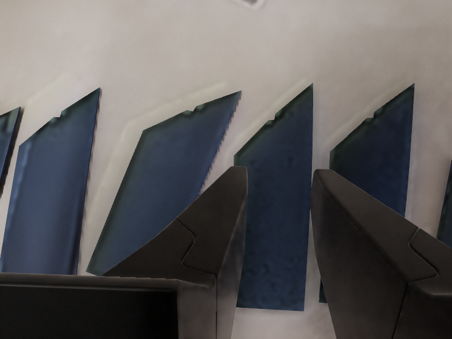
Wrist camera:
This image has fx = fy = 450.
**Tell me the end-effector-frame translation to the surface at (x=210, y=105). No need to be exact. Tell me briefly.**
Move the gripper 0.02 meters to the left, 0.01 meters up and 0.03 meters forward.

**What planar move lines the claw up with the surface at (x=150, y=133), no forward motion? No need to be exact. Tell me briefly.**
It needs 0.04 meters to the left and 0.00 meters up.

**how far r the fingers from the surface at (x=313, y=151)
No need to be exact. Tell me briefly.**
The fingertips are 0.03 meters from the surface at (x=313, y=151).

